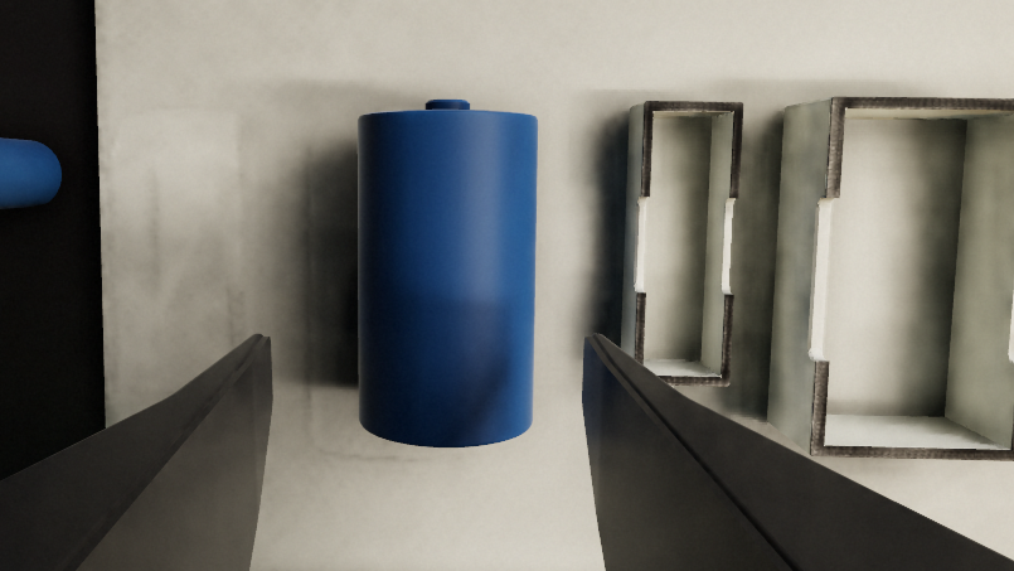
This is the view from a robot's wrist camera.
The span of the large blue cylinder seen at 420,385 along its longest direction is 0.059 metres.
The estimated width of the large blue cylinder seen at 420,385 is 0.032 metres.
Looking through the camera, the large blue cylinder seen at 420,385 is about 0.138 metres away.
